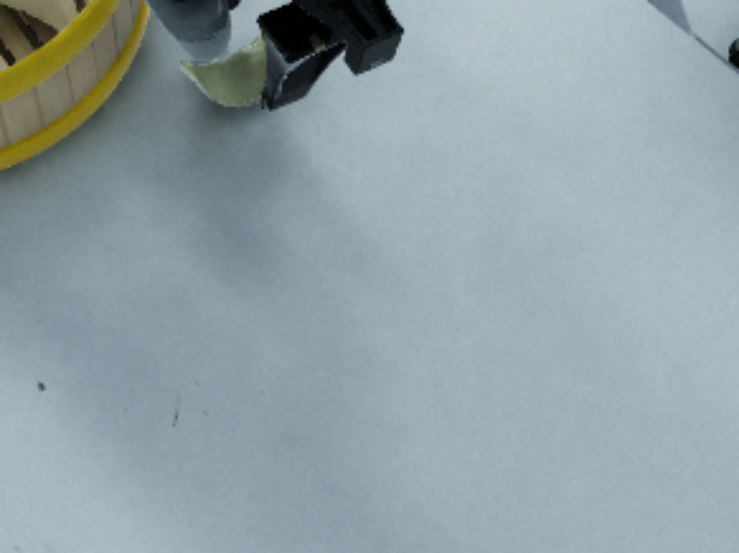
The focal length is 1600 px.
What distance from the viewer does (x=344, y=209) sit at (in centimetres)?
73.6

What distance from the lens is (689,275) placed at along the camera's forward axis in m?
0.73

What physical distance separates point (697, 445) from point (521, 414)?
75mm

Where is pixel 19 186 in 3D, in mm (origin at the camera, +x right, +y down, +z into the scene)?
(-161, -42, 730)

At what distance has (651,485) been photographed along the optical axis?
27.11 inches

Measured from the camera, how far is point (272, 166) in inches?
29.24

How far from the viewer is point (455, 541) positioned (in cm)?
67.2

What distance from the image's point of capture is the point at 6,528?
66.0 centimetres

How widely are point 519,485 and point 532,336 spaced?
0.229 feet

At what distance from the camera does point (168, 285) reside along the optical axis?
71.3cm

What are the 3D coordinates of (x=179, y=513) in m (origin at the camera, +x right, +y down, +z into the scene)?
(-0.080, 0.100, 0.668)

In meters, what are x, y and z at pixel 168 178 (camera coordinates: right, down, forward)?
(-0.092, -0.045, 0.736)

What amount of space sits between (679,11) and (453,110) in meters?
0.14

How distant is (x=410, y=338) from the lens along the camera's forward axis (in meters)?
0.71

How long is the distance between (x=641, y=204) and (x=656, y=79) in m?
0.07

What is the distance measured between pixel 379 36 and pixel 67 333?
0.623ft

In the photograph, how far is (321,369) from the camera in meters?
0.70
